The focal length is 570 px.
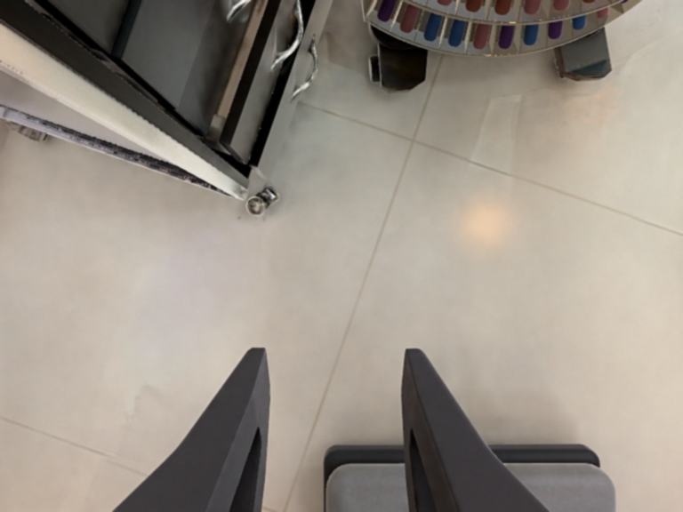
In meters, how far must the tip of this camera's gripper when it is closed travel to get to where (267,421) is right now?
0.02

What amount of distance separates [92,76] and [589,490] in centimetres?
91.2

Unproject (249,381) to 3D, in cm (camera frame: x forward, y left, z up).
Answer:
(9.8, 1.6, -2.2)

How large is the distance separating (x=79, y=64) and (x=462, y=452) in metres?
0.38

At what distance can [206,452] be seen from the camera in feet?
0.26

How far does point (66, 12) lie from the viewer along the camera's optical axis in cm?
34.3

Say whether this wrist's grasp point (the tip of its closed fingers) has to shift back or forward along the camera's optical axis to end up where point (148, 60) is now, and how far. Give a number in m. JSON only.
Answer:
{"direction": "forward", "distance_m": 0.337}

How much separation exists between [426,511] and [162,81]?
47.0 cm

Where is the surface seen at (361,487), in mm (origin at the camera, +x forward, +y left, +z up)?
(910, -32, -370)

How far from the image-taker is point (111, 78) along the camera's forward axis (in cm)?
41.4

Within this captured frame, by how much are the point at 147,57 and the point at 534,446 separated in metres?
0.91

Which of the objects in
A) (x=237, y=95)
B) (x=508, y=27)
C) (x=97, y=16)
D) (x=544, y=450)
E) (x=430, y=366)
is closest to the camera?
(x=430, y=366)

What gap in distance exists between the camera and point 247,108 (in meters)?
0.71

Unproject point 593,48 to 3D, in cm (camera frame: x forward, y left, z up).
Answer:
(100.9, -44.6, 36.7)

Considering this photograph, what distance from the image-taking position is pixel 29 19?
0.31 metres

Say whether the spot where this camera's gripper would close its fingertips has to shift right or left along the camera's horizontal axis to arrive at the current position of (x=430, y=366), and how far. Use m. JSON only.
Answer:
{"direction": "right", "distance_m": 0.017}

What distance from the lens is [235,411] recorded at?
0.09 meters

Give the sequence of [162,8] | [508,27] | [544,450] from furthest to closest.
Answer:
1. [544,450]
2. [508,27]
3. [162,8]

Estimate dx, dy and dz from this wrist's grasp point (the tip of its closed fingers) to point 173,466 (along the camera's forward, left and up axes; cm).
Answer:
(-4.0, 2.1, -0.5)

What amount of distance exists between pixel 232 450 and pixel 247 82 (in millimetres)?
658

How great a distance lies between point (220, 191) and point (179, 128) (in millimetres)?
398

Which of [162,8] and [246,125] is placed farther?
[246,125]

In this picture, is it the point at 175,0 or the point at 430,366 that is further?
the point at 175,0

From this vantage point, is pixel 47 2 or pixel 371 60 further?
pixel 371 60

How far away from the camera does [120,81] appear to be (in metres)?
0.43

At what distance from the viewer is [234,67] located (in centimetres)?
79.9

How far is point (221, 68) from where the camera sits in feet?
2.14
